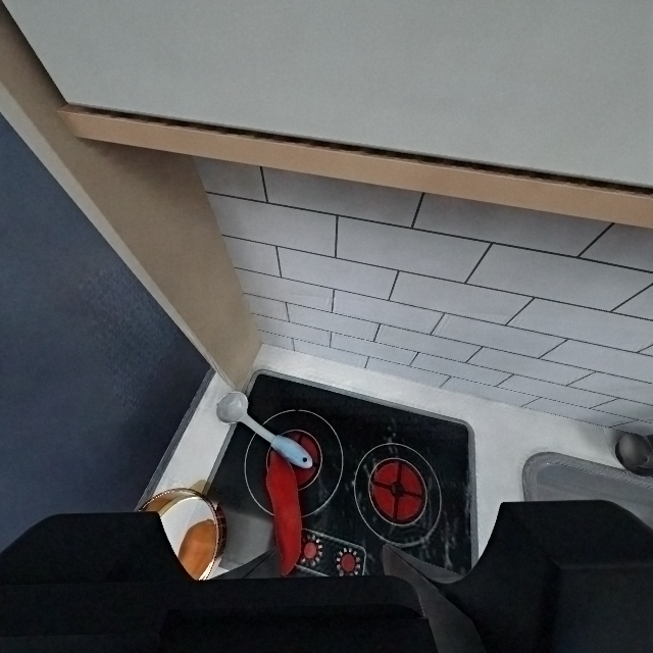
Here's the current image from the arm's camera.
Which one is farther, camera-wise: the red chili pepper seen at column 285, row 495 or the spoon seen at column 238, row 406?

The spoon

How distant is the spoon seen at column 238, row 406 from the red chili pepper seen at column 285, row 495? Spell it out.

One hundred fifteen millimetres

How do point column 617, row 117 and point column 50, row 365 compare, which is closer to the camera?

Point column 617, row 117

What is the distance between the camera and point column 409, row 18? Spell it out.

Sixty-three millimetres

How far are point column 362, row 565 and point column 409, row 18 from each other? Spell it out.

Three hundred fifty millimetres

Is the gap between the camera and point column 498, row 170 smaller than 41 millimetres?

No

